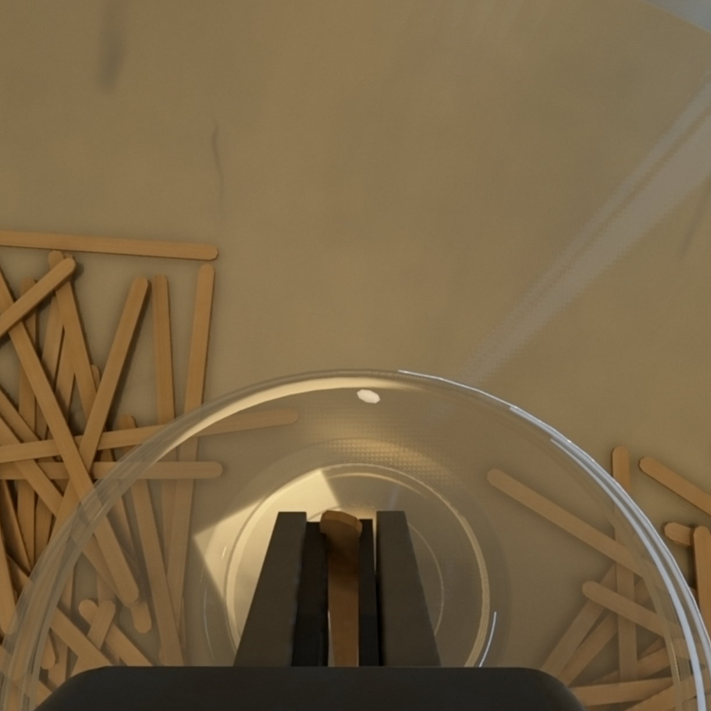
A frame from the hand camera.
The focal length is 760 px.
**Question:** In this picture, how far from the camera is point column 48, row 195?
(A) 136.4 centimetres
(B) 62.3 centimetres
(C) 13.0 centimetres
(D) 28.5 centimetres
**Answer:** D

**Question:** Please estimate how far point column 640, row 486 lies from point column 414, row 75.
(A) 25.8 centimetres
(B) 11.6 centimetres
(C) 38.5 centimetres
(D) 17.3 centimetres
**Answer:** D

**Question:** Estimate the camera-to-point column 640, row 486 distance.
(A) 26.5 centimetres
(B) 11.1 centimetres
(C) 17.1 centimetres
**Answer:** A

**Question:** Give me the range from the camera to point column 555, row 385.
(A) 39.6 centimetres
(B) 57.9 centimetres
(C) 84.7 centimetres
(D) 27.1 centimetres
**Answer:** D

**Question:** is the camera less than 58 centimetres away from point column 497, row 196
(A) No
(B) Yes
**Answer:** B

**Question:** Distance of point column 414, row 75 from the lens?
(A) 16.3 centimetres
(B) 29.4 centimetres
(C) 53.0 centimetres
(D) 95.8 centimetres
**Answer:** B

